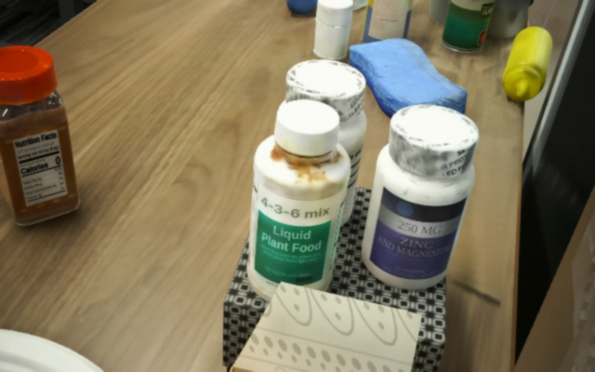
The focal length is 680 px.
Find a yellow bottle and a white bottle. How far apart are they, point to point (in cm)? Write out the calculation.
Yellow bottle: at (536, 43), depth ≈ 63.9 cm
White bottle: at (420, 207), depth ≈ 30.7 cm
Offset in the image plane ≈ 22.2 cm
Depth offset = 63.9 − 30.7 = 33.2 cm
Distance = √(offset in the image plane² + depth offset²) = √(22.2² + 33.2²) = 39.9 cm
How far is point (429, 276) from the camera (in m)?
0.335
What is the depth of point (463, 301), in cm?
42.0
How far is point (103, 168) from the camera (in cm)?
49.8
